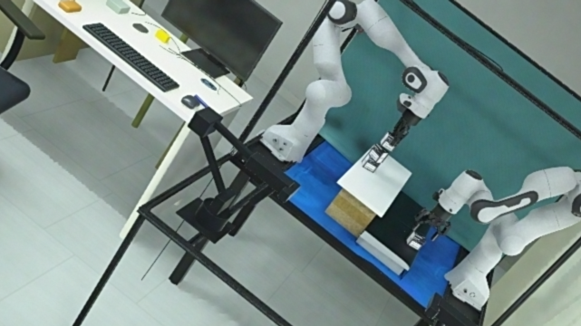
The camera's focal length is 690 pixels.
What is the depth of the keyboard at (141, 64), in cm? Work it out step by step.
True size ~ 43.4 cm
Edges: (90, 24), (173, 89)
Size in pixels = sqrt((173 - 90)**2 + (89 - 24)**2) = 105 px
Depth = focal length * true size / size in pixels = 690 * 43.4 / 105 = 285.2 cm
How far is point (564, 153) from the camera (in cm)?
302.9
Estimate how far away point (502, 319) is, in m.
2.563
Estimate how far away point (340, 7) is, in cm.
267.5
